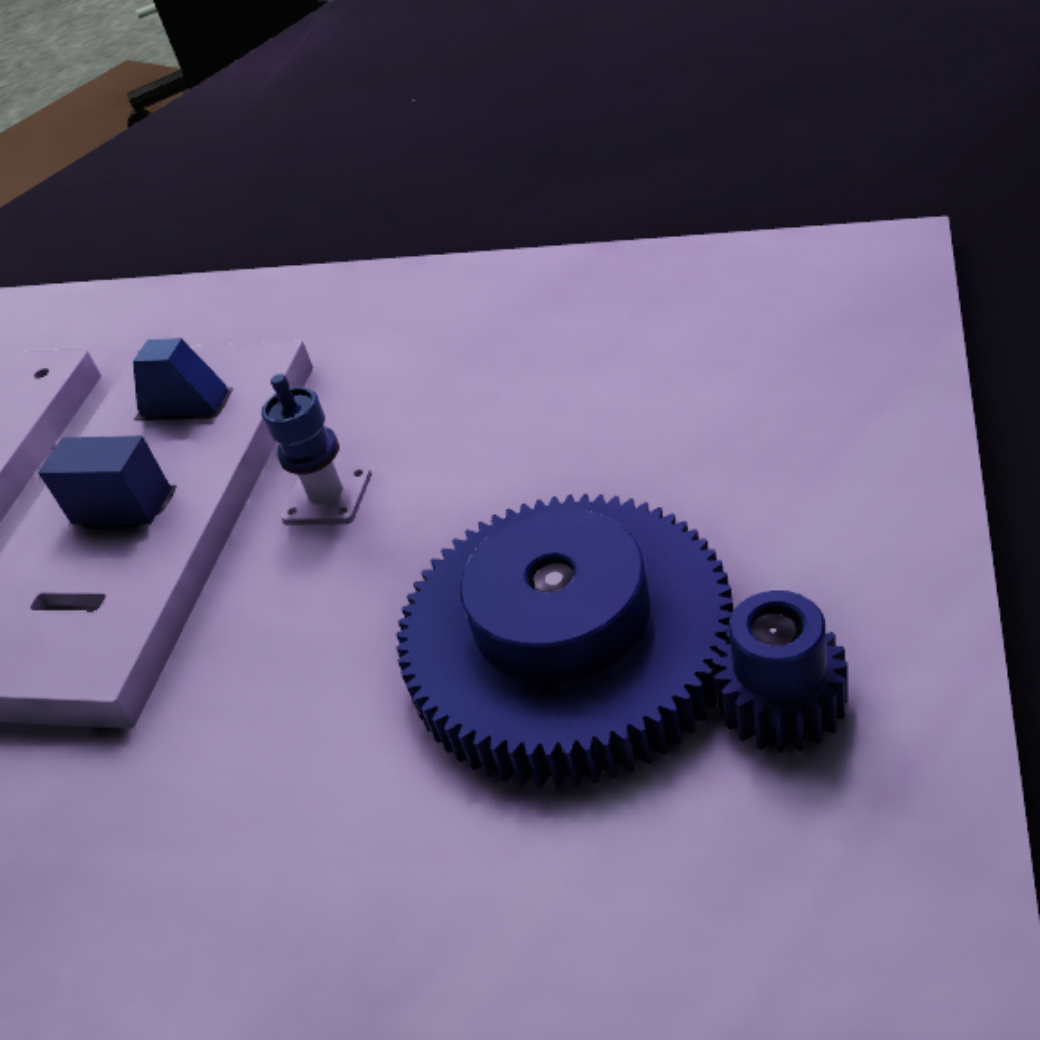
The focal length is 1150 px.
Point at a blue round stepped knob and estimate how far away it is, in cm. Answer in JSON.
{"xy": [315, 441], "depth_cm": 24.8}
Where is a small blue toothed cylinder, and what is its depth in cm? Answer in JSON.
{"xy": [750, 699], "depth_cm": 18.9}
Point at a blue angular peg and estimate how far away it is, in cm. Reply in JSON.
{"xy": [161, 363], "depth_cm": 27.4}
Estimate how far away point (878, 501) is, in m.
0.229
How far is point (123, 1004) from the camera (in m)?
0.184
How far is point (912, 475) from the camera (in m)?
0.232
